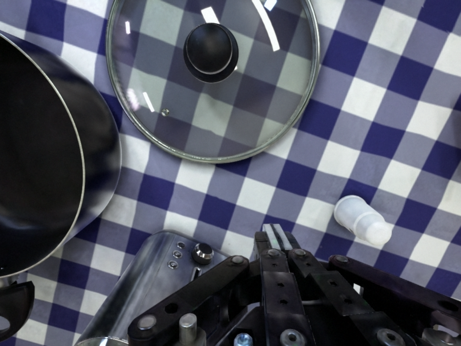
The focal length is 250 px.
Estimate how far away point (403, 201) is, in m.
0.34
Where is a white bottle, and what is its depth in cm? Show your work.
Location: (361, 219)
Edges: (337, 201), (389, 239)
Span in the image = sqrt((389 - 337)^2 + (239 - 201)^2) = 64 px
Actual span ≈ 7.7 cm
Distance = focal length * actual span / span in the image = 250 * 7.7 / 64 = 30.1 cm
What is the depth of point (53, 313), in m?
0.38
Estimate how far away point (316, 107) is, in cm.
30.9
